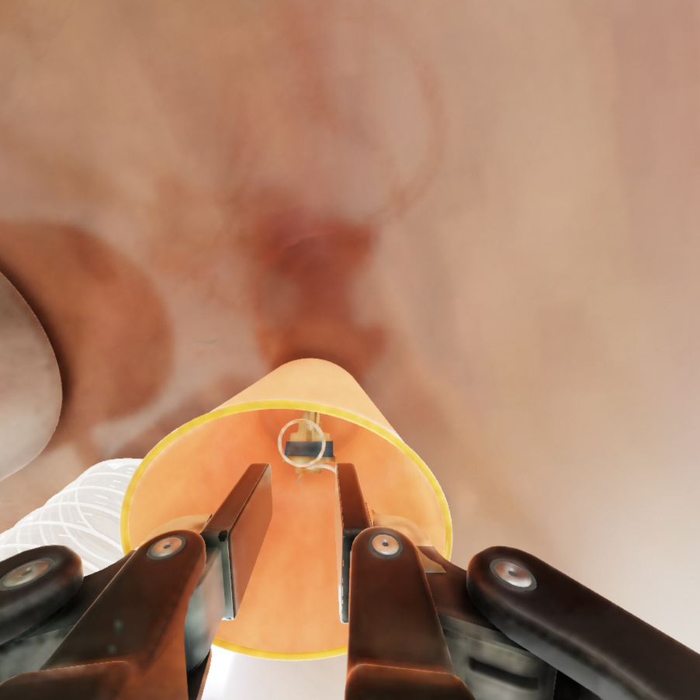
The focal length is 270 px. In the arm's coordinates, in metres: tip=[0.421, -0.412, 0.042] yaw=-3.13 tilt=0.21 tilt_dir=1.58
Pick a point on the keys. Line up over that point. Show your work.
Keys: pixel (315, 450)
Where the gripper would land: (309, 434)
Gap right in the image ≈ 0.003 m
Gap up in the image ≈ -0.007 m
Image right, in the arm's axes = (cos(yaw), sin(yaw)) = (cos(-3.13), sin(-3.13)) = (-1.000, -0.012)
Image up, in the arm's axes = (-sin(yaw), cos(yaw)) = (0.012, -1.000)
Move = gap right * image right + gap up * image up = 0.003 * (-1.000, -0.012) + (-0.007) * (0.012, -1.000) = (-0.003, 0.007) m
New position = tip + move = (0.421, -0.412) + (-0.003, 0.007) = (0.418, -0.405) m
Length of the move = sqrt((-0.003)^2 + 0.007^2) = 0.008 m
Lined up to begin with (within 0.02 m)? 0.008 < 0.02, so yes
